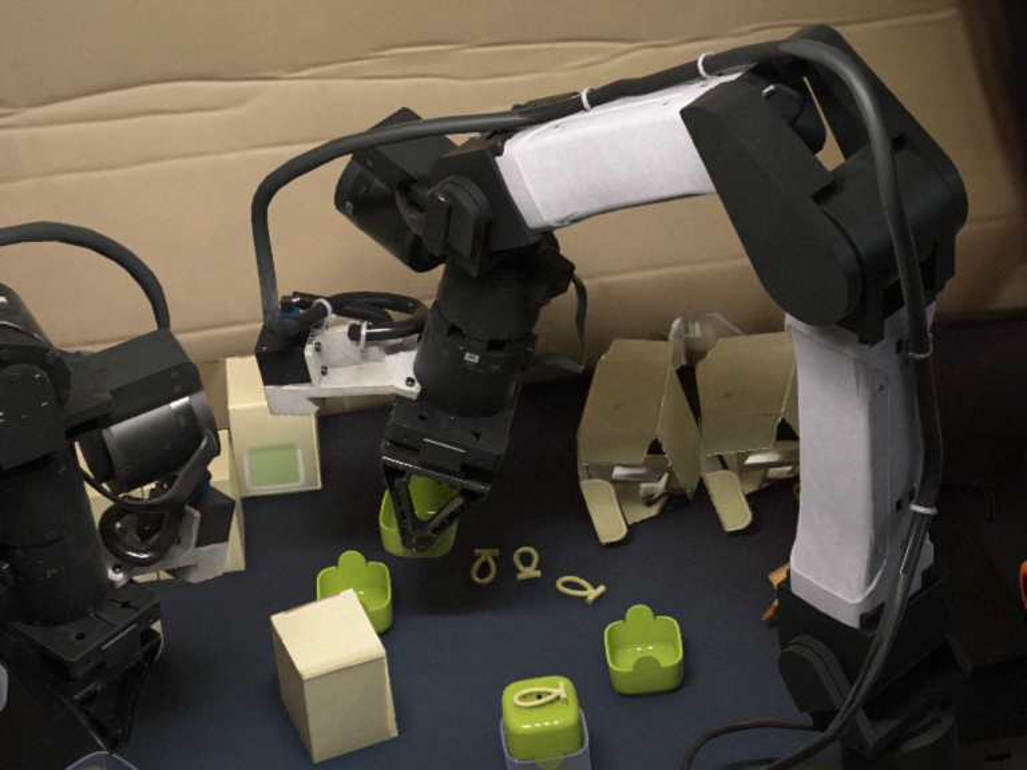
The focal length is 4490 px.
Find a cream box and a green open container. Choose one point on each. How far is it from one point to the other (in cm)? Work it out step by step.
Cream box: pixel (334, 649), depth ≈ 246.3 cm
Green open container: pixel (654, 643), depth ≈ 253.1 cm
Offset in the image plane ≈ 18.0 cm
Depth offset = 253.1 - 246.3 = 6.8 cm
Distance = sqrt(offset in the image plane^2 + depth offset^2) = sqrt(18.0^2 + 6.8^2) = 19.2 cm
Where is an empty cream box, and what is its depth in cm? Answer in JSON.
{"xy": [756, 374], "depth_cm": 264.4}
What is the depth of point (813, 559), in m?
2.297
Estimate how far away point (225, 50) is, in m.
2.606
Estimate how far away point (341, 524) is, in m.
2.664
